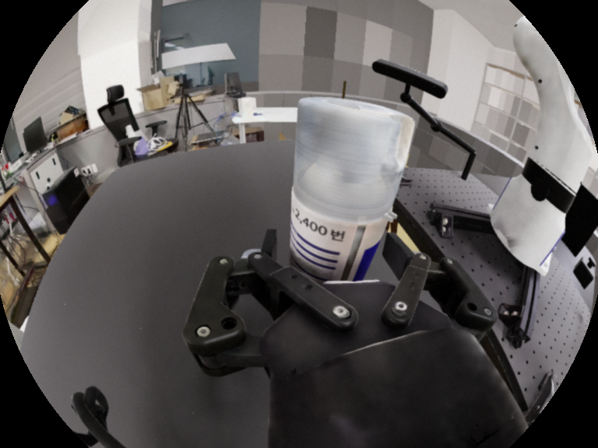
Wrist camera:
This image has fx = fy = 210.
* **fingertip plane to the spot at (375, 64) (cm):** 29.9
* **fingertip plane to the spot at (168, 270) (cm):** 5.8
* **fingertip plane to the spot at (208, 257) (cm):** 8.7
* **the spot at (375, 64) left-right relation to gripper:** right
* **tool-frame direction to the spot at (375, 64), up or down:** up
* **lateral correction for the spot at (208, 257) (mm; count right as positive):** -152
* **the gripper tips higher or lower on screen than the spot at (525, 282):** higher
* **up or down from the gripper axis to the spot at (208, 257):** down
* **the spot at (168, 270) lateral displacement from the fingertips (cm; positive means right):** -20.8
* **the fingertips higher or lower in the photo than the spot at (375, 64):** lower
